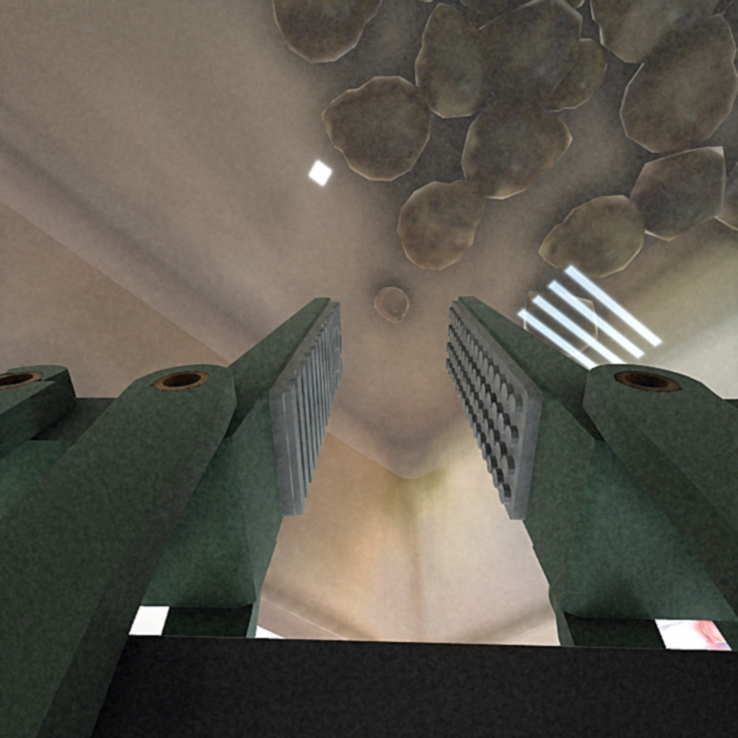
nearest to cam (pixel (11, 294)|pixel (574, 723)) - pixel (574, 723)
nearest to cam (pixel (105, 476)|pixel (469, 610)) - pixel (105, 476)
nearest to cam (pixel (355, 651)|pixel (546, 583)) - pixel (355, 651)
sensor-to-pixel (452, 463) distance - 16.8cm
